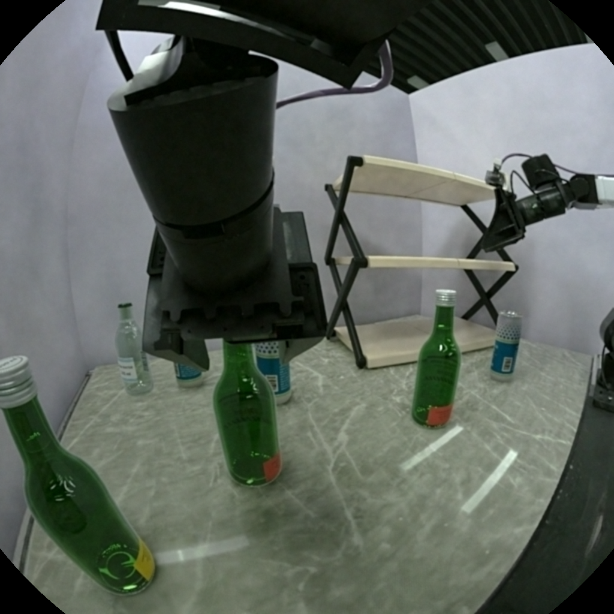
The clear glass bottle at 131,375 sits 39.0 cm from the camera.
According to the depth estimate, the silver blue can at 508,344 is 40.1 cm from the camera.
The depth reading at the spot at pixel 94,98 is 38.4 cm.
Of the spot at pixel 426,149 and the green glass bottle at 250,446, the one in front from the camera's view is the green glass bottle at 250,446.
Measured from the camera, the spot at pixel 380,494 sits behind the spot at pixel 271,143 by 13.6 cm.
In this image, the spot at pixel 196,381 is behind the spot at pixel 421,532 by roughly 29.5 cm.
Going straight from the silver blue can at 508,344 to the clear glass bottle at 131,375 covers 68.2 cm.
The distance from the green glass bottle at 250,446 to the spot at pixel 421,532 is 17.8 cm.
